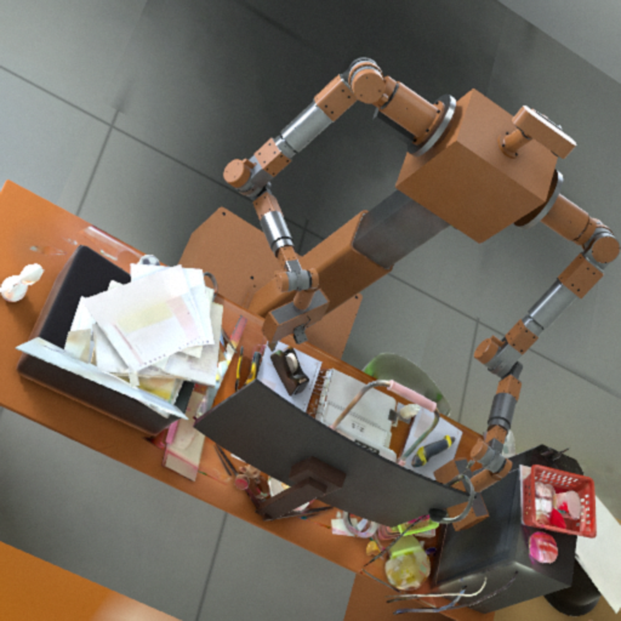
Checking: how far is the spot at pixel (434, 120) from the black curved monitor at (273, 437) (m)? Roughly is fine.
0.8
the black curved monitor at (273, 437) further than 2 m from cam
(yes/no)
Yes
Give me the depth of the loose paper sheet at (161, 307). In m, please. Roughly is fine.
3.0
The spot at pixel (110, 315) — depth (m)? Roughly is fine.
2.9
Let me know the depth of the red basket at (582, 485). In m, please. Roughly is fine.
3.2
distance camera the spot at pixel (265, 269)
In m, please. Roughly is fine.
4.1
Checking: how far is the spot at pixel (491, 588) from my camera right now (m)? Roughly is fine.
3.3
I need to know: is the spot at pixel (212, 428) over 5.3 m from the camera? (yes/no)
No
